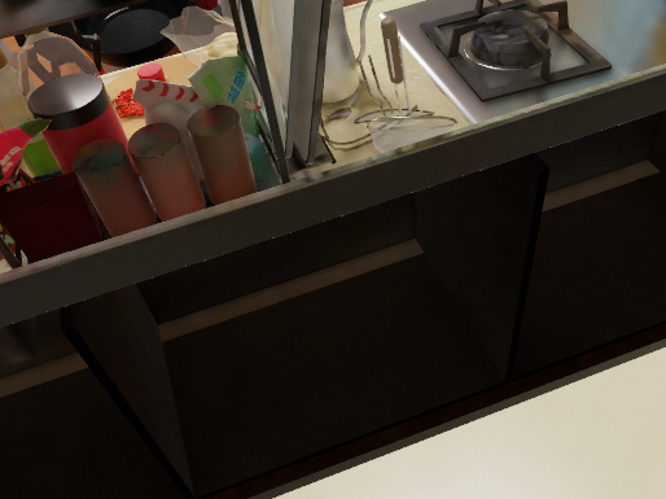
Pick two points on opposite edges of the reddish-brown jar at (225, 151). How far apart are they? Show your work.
Physical size ≈ 6.9 cm
Opposite edges: (198, 160), (246, 145)
Size in pixels = √((246 - 198)² + (160 - 145)²) = 50 px
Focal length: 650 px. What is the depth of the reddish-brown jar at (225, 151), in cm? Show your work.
Depth = focal length × physical size / size in pixels = 650 × 6.9 / 50 = 89.7 cm
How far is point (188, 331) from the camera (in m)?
1.781
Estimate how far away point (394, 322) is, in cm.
172.5
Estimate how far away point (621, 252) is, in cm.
179.5
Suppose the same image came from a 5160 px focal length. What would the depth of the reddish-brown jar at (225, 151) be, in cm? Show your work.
Depth = focal length × physical size / size in pixels = 5160 × 6.9 / 50 = 712.1 cm
